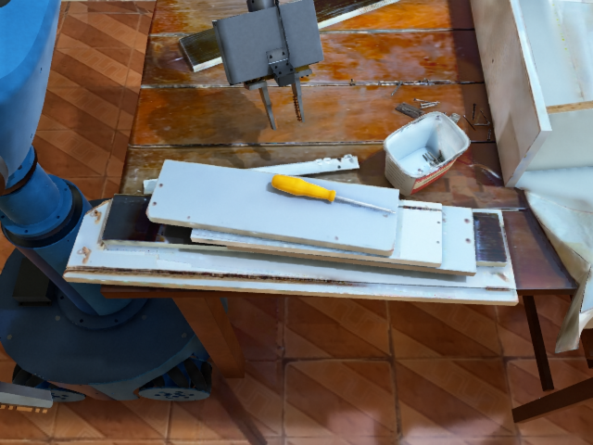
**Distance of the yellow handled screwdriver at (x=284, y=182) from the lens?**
0.73 m

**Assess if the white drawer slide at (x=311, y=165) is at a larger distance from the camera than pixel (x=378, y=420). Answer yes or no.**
no

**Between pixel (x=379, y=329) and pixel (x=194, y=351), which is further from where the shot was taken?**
pixel (x=379, y=329)

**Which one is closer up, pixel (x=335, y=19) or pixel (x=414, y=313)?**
pixel (x=335, y=19)

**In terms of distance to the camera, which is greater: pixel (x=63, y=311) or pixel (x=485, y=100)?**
pixel (x=63, y=311)

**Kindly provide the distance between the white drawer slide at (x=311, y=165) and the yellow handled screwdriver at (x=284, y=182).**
0.14 m

